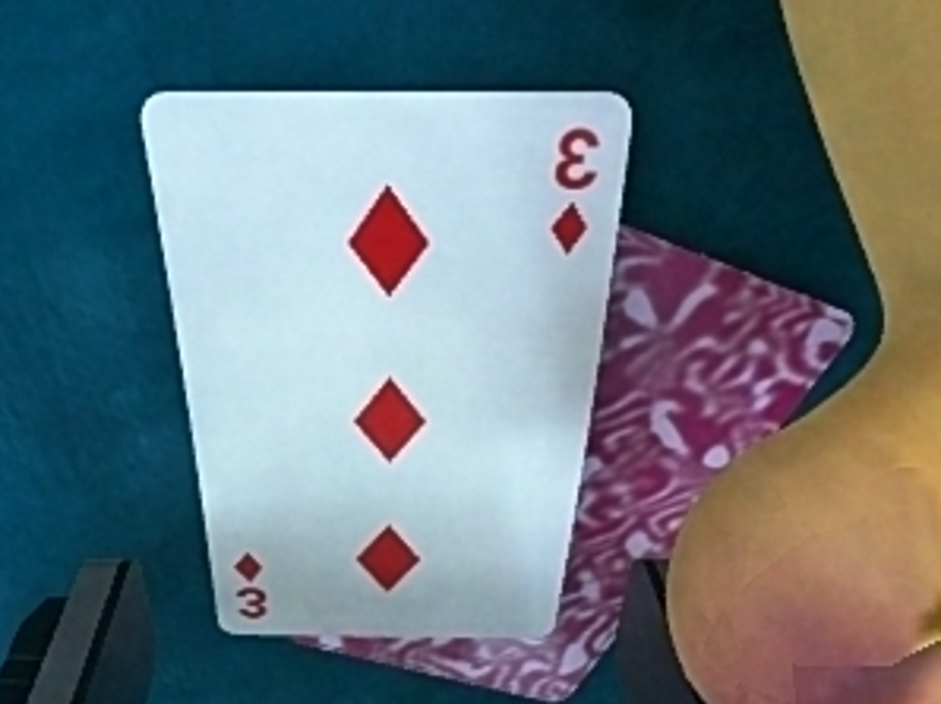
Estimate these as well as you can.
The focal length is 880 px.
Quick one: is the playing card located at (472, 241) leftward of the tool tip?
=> no
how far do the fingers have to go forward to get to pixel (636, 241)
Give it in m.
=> That'd be 0.016m.
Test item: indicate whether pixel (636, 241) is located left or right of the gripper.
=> Easy: right.
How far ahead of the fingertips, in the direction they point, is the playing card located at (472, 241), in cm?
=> Roughly 1.3cm ahead of the tips.
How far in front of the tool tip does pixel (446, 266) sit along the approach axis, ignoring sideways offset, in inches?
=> Around 0.5in to go.
